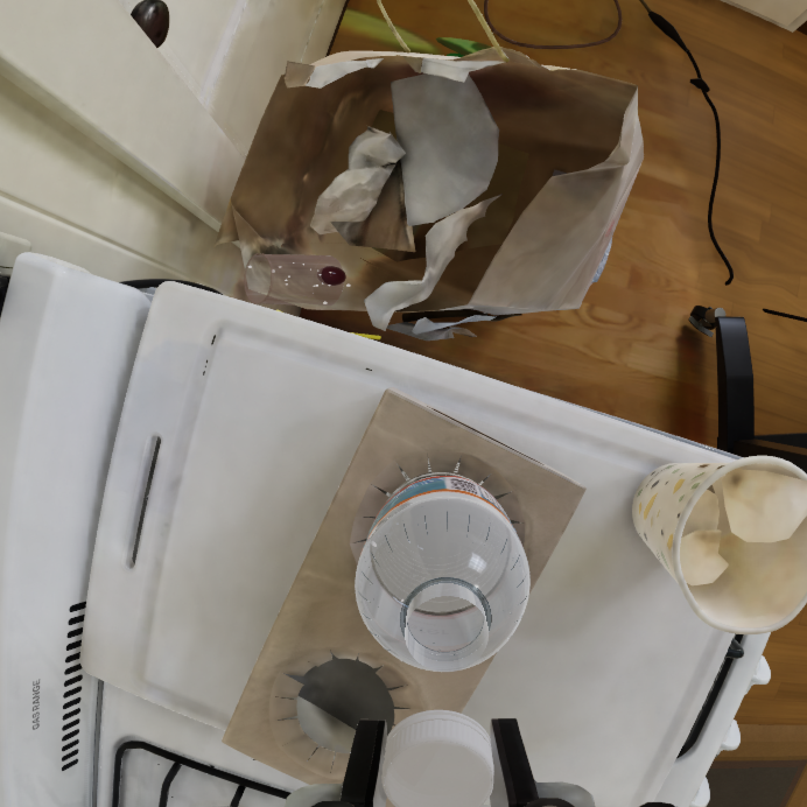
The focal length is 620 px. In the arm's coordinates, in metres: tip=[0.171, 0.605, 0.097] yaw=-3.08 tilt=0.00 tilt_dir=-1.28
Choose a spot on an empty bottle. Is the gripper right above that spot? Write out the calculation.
Empty bottle: pixel (437, 618)
Where the gripper would land: (435, 666)
Gap right in the picture ≈ 0.002 m
Gap up in the picture ≈ -0.011 m, after correcting for the viewing angle (in raw pixels, the point is above the landing spot)
Picture right, in the arm's axes = (cos(yaw), sin(yaw)) = (cos(-3.08), sin(-3.08)) = (-0.998, -0.062)
Picture up, in the arm's axes = (-sin(yaw), cos(yaw)) = (0.062, -0.998)
Move = gap right * picture right + gap up * picture up = 0.002 * (-0.998, -0.062) + (-0.011) * (0.062, -0.998) = (-0.003, 0.011) m
Target = tip + move = (0.171, 0.605) + (-0.003, 0.011) = (0.168, 0.616) m
Distance to move = sqrt((-0.003)^2 + 0.011^2) = 0.011 m
Lined up (within 0.02 m)? 0.011 < 0.02, so yes
